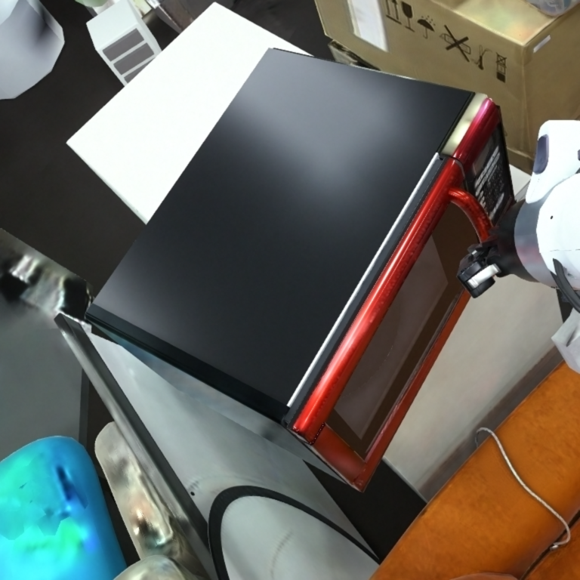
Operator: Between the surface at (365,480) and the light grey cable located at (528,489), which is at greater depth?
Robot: That's the light grey cable located at (528,489).
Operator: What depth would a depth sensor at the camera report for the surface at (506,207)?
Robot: Approximately 109.2 centimetres.
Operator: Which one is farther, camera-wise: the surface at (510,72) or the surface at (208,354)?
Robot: The surface at (510,72) is farther.
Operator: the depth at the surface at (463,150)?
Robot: It's 91.0 centimetres away.
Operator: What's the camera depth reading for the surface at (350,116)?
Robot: Maybe 98.6 centimetres.
